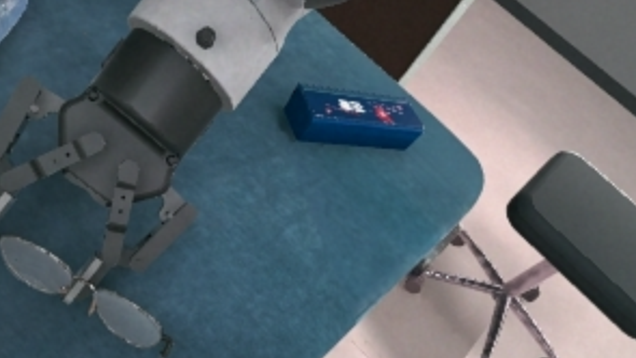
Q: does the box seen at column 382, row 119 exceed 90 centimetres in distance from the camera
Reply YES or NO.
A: NO
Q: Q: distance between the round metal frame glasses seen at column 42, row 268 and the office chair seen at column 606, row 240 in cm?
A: Around 143.7 centimetres.
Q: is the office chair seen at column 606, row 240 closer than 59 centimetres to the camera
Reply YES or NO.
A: NO
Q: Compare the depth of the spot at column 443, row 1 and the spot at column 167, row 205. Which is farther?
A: The spot at column 443, row 1 is deeper.
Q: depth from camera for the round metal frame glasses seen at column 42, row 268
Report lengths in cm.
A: About 29.8 centimetres from the camera.
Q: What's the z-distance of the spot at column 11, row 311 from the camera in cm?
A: Approximately 29.8 centimetres.
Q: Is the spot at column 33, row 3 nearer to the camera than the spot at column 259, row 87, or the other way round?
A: The spot at column 33, row 3 is closer.
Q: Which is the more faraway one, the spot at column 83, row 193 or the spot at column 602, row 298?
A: The spot at column 602, row 298 is further away.
